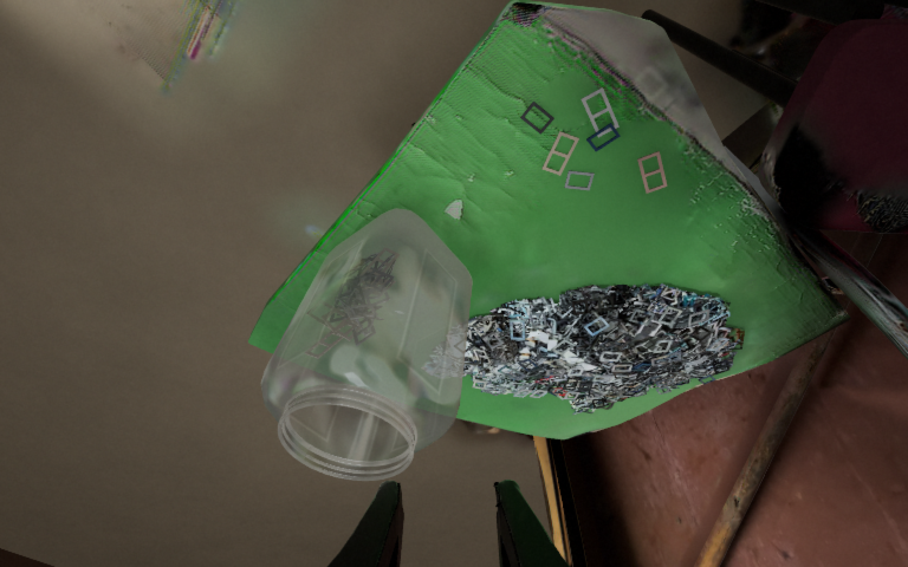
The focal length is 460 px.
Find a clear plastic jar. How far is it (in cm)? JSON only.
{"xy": [389, 375], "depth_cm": 25.9}
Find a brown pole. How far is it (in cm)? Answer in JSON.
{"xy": [770, 441], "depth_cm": 58.2}
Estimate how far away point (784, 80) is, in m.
0.433
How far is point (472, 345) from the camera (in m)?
0.459
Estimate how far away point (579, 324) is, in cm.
43.0
